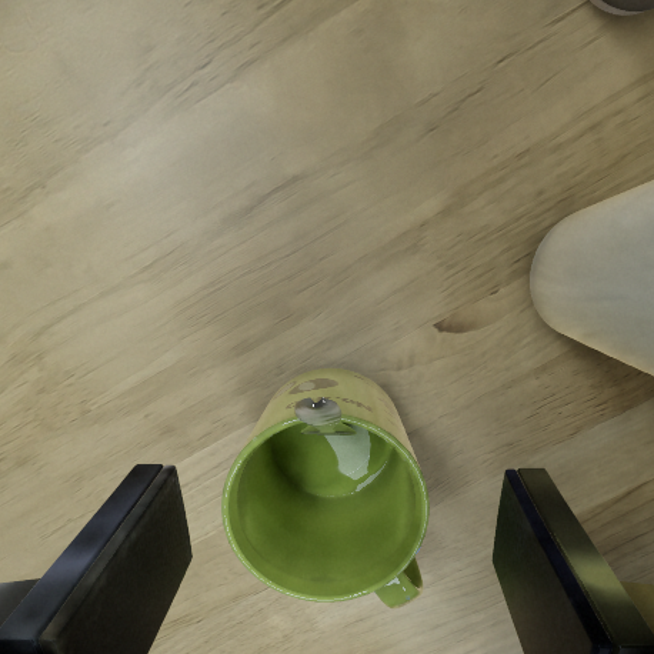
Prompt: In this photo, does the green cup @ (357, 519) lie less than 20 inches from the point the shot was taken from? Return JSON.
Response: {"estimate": true}

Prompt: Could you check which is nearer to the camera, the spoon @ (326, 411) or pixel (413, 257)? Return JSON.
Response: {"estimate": "spoon @ (326, 411)"}

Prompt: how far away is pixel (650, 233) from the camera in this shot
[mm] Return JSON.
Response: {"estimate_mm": 152}

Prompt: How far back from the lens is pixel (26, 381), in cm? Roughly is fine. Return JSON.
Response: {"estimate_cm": 28}

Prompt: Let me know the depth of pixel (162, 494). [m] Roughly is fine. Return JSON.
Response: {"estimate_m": 0.08}

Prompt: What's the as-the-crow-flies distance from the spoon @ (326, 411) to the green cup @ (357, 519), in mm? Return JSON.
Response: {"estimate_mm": 156}

